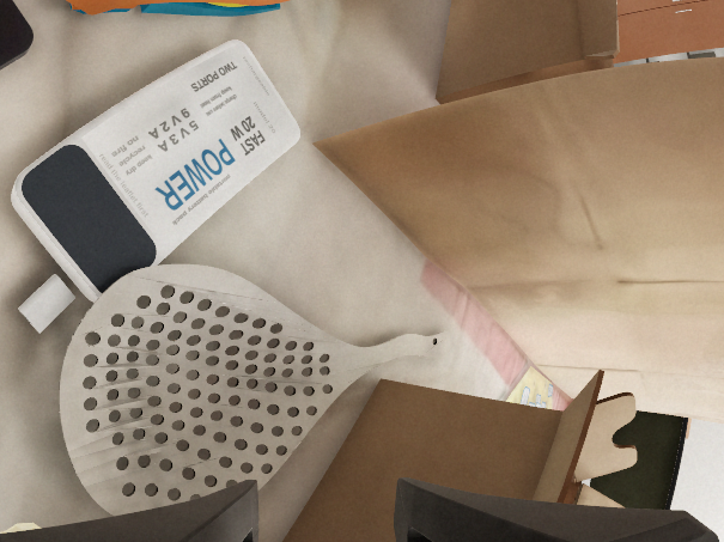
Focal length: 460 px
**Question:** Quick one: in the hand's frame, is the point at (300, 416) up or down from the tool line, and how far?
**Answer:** Shift 33 millimetres down.

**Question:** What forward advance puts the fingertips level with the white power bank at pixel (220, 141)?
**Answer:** 116 millimetres from the fingertips.

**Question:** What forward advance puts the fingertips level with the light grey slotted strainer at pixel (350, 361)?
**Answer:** 180 millimetres from the fingertips.

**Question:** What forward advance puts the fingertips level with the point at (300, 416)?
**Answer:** 151 millimetres from the fingertips.

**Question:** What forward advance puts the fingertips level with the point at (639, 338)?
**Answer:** 249 millimetres from the fingertips.

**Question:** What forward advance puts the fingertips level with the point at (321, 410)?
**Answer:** 160 millimetres from the fingertips.

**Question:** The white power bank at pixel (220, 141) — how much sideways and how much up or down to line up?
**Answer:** Roughly 45 millimetres left and 116 millimetres up.

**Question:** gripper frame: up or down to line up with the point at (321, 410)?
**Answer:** Shift down.

